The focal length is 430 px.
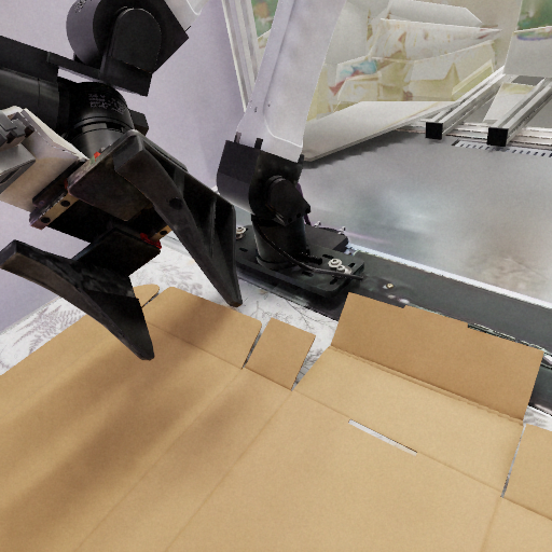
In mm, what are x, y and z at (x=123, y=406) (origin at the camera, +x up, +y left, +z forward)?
(-128, 149, 421)

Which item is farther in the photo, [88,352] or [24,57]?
[88,352]

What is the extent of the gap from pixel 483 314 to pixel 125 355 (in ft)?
1.260

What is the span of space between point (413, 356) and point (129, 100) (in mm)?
561

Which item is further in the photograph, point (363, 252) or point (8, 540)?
point (363, 252)

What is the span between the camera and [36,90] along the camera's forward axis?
29.9 cm

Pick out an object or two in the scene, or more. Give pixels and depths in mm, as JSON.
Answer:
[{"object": "flat rectangular board", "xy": [339, 135], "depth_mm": 858}]

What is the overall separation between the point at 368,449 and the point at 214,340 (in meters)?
0.201

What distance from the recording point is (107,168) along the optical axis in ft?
0.860

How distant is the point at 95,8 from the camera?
0.296m

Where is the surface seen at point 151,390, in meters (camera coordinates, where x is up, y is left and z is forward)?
(-0.115, 0.125, 0.431)

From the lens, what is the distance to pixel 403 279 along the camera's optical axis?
0.500 meters

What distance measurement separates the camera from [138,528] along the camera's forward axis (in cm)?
32.4

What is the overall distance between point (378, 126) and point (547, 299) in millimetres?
509

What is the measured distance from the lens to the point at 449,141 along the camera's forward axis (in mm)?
790

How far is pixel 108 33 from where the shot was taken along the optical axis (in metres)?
0.303

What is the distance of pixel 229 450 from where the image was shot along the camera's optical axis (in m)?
0.364

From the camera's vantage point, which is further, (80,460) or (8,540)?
(80,460)
